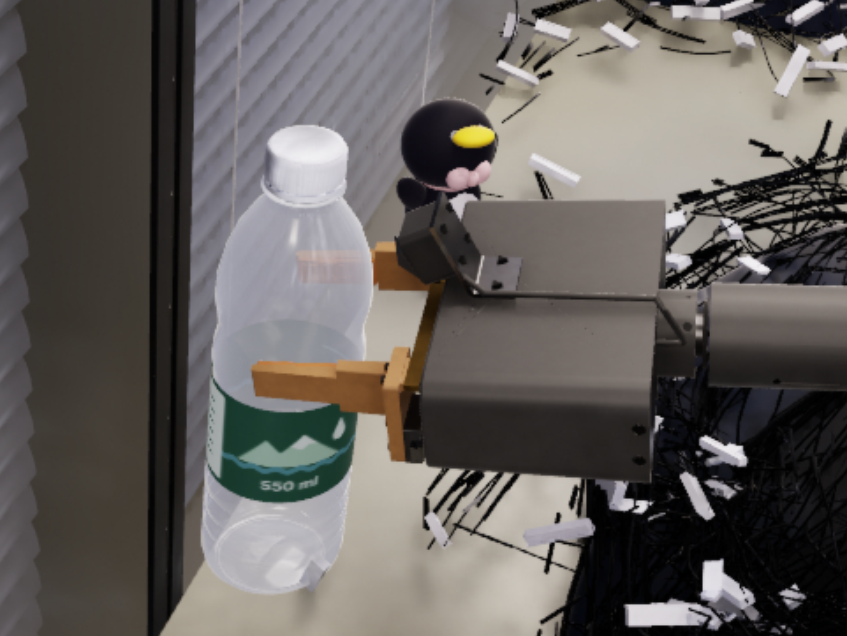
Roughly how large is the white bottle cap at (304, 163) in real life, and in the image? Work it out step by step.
Actual size ≈ 3.2 cm
Opposite edges: (264, 163), (346, 163)
Apparent size = 346 - 264 = 82 px
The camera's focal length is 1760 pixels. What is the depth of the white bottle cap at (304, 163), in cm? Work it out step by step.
Distance = focal length · actual size / apparent size = 1760 · 3.2 / 82 = 68.7 cm
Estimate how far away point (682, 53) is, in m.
1.28
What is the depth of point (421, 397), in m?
0.67
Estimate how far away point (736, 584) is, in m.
0.72
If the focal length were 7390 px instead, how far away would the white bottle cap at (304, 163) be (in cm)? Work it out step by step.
Distance = focal length · actual size / apparent size = 7390 · 3.2 / 82 = 288.4 cm
